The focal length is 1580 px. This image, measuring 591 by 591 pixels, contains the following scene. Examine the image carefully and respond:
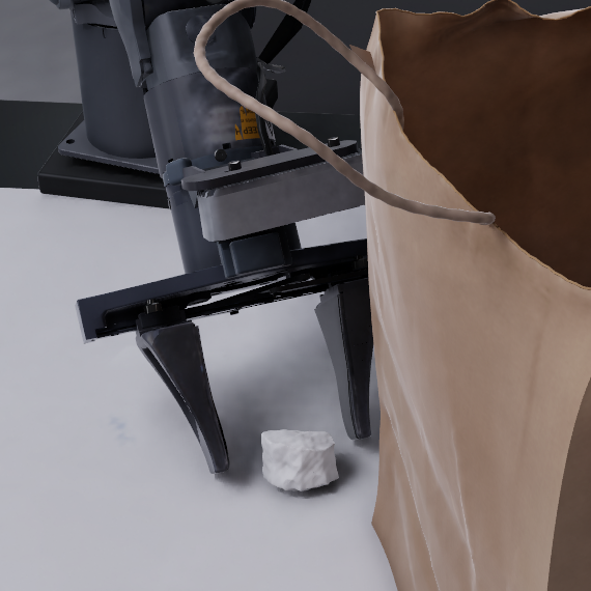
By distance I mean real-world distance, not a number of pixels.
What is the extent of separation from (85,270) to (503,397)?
459mm

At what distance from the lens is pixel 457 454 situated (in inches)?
19.83

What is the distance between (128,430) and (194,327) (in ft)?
0.285

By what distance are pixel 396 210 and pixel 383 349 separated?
138mm

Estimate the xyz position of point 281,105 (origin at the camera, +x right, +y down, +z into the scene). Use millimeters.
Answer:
(-10, -136, 1131)

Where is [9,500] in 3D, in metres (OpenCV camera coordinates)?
(-0.134, 0.096, 0.741)

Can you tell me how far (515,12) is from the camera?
0.575m

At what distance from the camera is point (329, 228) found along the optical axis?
904mm

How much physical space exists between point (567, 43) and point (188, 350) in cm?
23.0

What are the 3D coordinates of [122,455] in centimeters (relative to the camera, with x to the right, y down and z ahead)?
(-8.3, 7.7, 76.2)

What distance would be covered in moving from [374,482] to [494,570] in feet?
0.796

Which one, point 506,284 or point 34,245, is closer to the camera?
point 506,284

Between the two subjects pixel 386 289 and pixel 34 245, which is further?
pixel 34 245

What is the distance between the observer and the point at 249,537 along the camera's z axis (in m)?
0.715

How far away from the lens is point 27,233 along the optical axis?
35.94 inches

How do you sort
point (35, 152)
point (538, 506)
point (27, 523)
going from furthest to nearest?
point (35, 152), point (27, 523), point (538, 506)

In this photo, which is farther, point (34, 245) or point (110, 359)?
point (34, 245)

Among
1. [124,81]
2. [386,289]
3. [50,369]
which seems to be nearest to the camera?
[386,289]

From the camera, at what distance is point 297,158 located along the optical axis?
0.672 m

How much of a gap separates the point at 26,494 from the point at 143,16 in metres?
0.230

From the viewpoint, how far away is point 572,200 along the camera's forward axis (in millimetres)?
643

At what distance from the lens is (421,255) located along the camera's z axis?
49.2cm

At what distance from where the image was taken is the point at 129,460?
75.9cm
